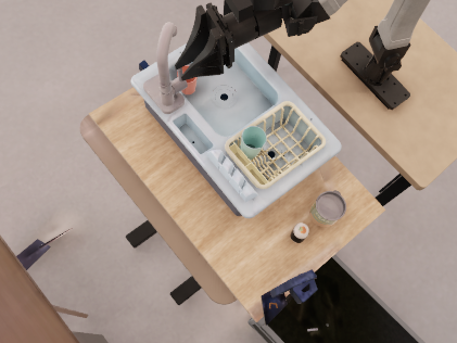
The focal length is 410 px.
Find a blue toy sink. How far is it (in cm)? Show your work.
Pixel: (219, 117)
Endpoints: (179, 148), (274, 69)
Span in the image = √((274 − 179)² + (148 − 69)²) = 124 px
True span ≈ 27.2 cm
Distance = focal length × true span / span in the image = 410 × 27.2 / 124 = 89.9 cm
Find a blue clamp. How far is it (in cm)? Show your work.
Pixel: (270, 301)
Endpoints: (262, 311), (316, 277)
Span in the image = √((316 − 262)² + (311 − 277)²) = 64 px
True span ≈ 13.0 cm
Distance = focal length × true span / span in the image = 410 × 13.0 / 64 = 83.3 cm
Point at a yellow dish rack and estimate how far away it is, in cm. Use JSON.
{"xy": [232, 150], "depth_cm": 84.8}
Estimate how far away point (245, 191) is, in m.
0.79
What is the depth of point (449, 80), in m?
1.07
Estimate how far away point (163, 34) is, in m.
0.70
